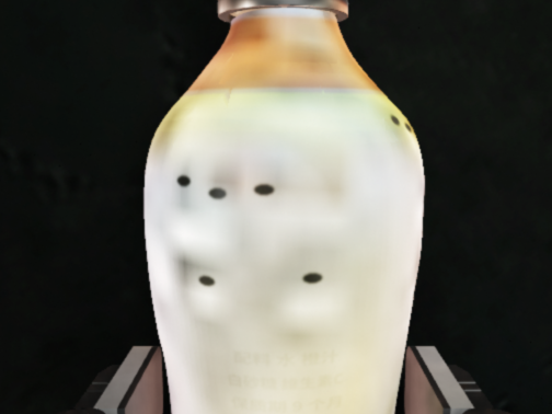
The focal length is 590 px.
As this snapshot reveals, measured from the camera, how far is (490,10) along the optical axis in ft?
0.649

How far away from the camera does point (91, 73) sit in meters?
0.185

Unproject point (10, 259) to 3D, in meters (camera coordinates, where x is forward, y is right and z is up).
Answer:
(0.187, -0.084, -0.016)

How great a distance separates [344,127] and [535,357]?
0.468 feet

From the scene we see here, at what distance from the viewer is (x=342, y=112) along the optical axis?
4.67 inches

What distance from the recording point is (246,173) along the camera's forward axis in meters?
0.113

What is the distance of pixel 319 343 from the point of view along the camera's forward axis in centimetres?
11.9

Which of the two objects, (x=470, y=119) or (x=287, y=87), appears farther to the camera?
(x=470, y=119)

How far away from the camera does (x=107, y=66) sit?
0.185 metres

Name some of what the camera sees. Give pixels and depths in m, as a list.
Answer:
- drink bottle (283,383): 0.121 m

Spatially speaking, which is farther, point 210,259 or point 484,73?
point 484,73

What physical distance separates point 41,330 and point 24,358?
11mm

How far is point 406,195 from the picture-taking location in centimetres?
12.5

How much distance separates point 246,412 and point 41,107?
0.116 meters

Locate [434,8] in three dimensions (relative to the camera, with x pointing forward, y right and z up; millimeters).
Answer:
(195, 53, 66)

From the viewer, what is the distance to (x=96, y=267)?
0.191m

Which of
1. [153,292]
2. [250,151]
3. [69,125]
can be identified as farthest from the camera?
[69,125]

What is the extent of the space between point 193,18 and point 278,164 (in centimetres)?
9.4
